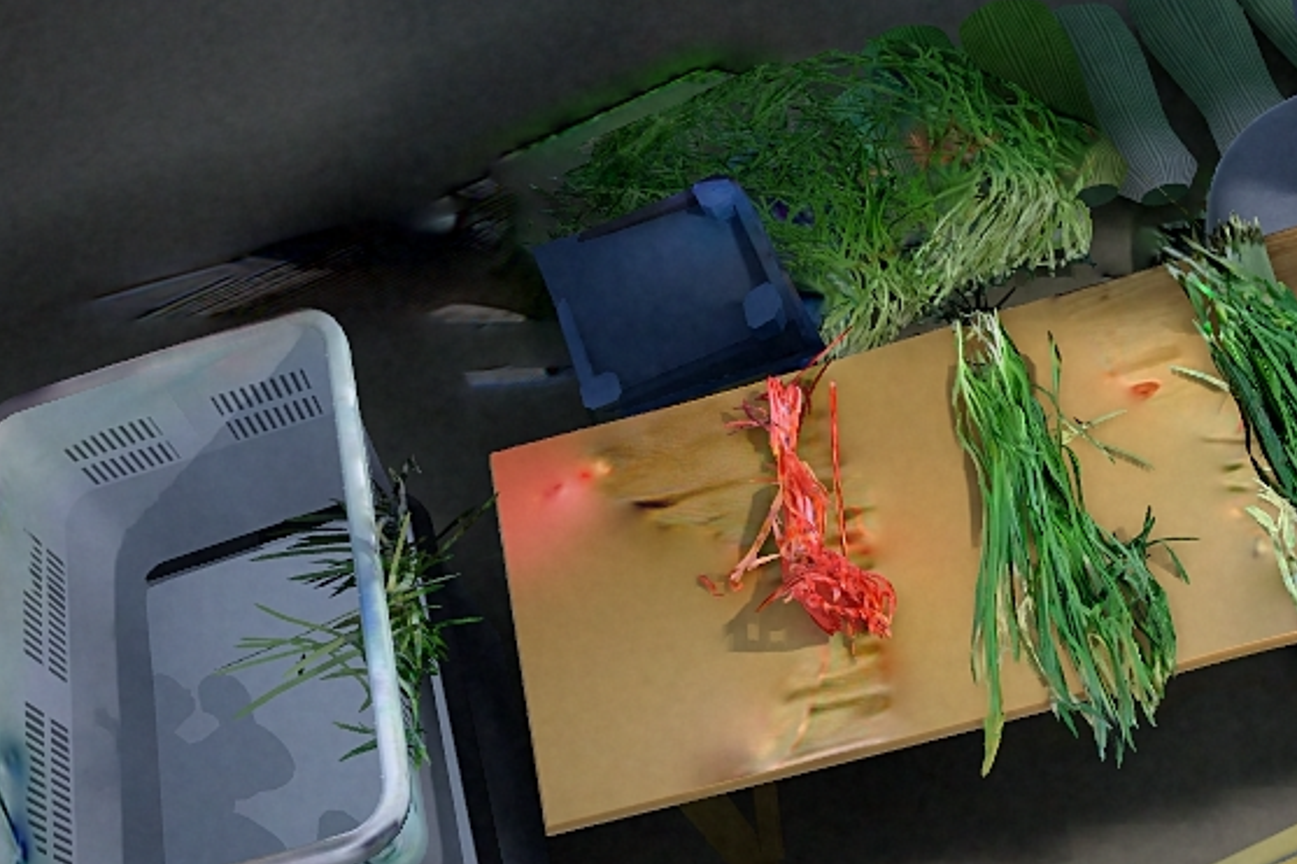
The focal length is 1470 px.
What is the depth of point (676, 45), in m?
2.77
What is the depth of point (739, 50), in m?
2.73
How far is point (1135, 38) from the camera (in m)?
2.44
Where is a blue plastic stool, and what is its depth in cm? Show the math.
Location: (695, 303)
Endpoints: (568, 348), (782, 261)
Size in pixels = sqrt((782 - 568)**2 + (348 - 261)**2) = 231 px
Physical size ~ 31.0 cm
Distance from the camera = focal length * physical size / size in pixels = 1470 * 31.0 / 231 = 197.3 cm
